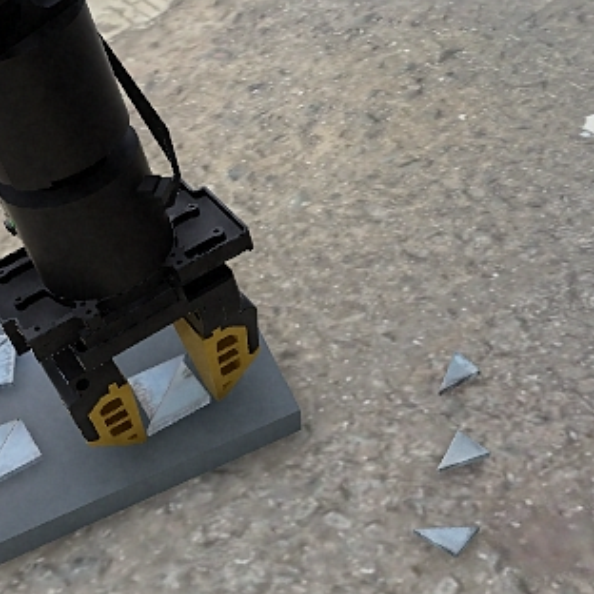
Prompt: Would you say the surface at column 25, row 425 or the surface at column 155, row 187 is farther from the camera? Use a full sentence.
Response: Seen from the camera, of the surface at column 25, row 425 and the surface at column 155, row 187 the further one is the surface at column 25, row 425.

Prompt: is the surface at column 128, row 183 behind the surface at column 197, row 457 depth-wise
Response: No

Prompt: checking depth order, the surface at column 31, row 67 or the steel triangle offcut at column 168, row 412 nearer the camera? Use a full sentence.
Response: Of the surface at column 31, row 67 and the steel triangle offcut at column 168, row 412, nearest the camera position is the surface at column 31, row 67.

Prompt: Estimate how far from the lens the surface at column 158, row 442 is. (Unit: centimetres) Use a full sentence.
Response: The surface at column 158, row 442 appears at a camera distance of 48.5 cm.

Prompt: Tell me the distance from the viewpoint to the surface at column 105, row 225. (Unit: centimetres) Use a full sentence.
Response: The depth at the surface at column 105, row 225 is 39.1 cm.

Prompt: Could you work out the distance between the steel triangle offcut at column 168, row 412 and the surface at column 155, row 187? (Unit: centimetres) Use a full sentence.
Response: As the crow flies, the steel triangle offcut at column 168, row 412 to the surface at column 155, row 187 is 13.5 cm.

